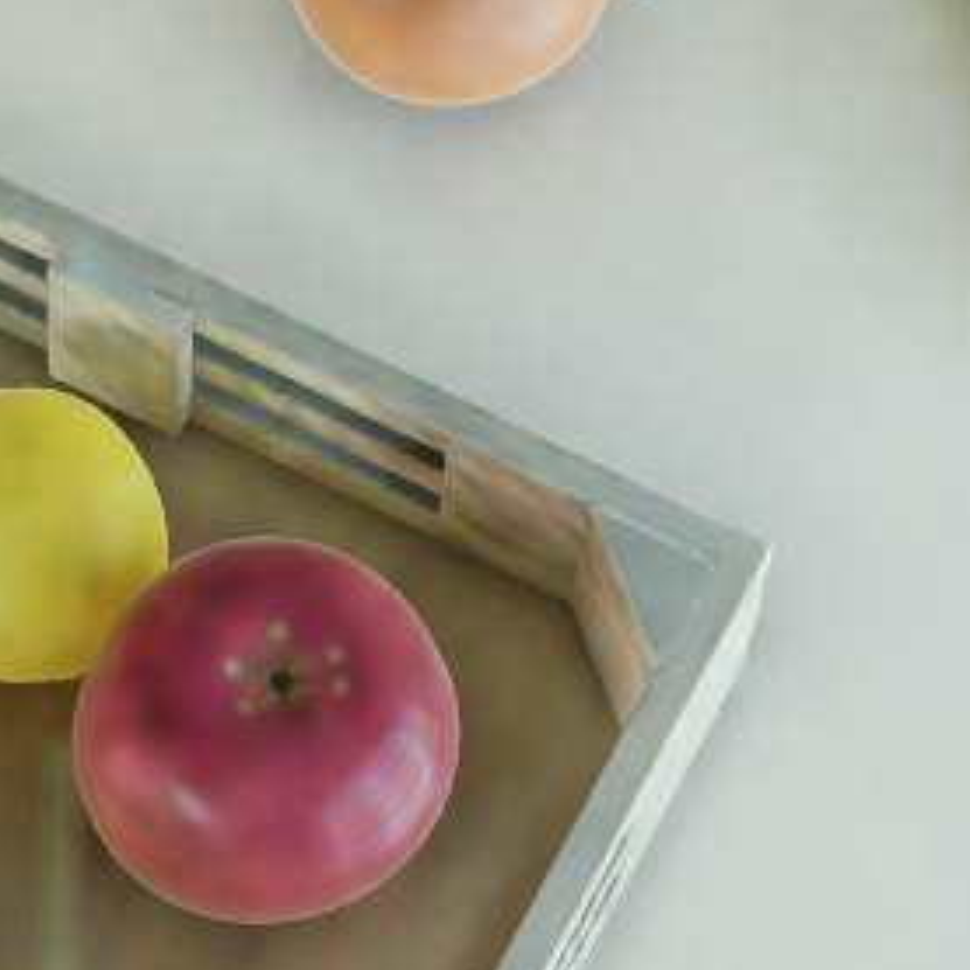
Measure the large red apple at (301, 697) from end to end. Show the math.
True size ≈ 7.6 cm
Edge pixels: (128, 871), (402, 597)
Size in pixels = √((402 − 128)² + (871 − 597)²) = 387 px
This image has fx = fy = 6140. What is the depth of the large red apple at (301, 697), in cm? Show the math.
Depth = focal length × true size ÷ size in pixels = 6140 × 7.6 ÷ 387 = 120.6 cm
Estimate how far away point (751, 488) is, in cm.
130.4
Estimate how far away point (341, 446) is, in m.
1.27
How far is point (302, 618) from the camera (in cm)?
119.9
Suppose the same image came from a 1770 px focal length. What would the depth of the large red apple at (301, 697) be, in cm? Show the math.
Depth = focal length × true size ÷ size in pixels = 1770 × 7.6 ÷ 387 = 34.8 cm
